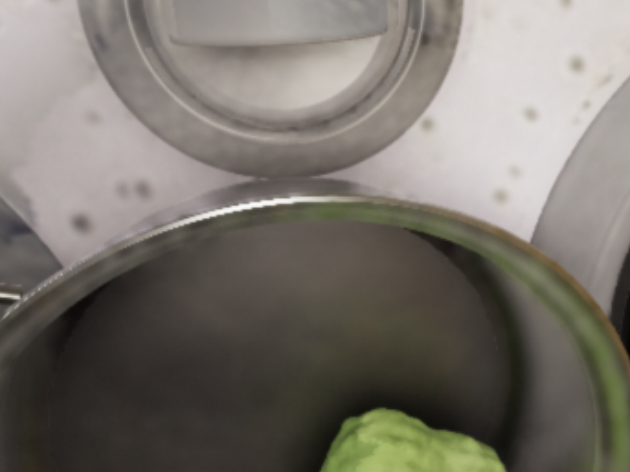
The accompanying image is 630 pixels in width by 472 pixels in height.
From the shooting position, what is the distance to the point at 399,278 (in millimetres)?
130

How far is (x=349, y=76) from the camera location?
11.2 cm

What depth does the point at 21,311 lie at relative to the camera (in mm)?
90

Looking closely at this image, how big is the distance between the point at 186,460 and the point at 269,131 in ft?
0.190

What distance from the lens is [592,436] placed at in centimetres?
11.8

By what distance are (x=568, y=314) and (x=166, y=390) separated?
0.216 ft

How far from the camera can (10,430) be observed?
0.128m

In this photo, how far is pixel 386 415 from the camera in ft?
0.414

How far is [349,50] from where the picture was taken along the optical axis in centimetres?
11.0

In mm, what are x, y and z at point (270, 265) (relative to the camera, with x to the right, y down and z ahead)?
(-6, 5, 126)

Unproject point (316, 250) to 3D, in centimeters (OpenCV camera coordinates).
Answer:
(0.1, 0.2, 12.6)

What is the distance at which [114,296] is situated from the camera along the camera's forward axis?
0.125 m

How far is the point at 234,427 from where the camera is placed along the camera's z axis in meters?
0.136

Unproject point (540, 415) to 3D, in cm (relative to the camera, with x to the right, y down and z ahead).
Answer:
(4.1, 3.3, 13.6)

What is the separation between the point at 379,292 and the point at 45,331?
5.0cm

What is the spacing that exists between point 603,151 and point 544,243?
1.9cm

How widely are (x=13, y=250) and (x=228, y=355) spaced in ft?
0.117

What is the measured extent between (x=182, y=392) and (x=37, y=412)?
0.069 ft

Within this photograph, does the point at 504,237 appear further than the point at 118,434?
No

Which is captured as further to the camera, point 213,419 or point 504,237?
point 213,419
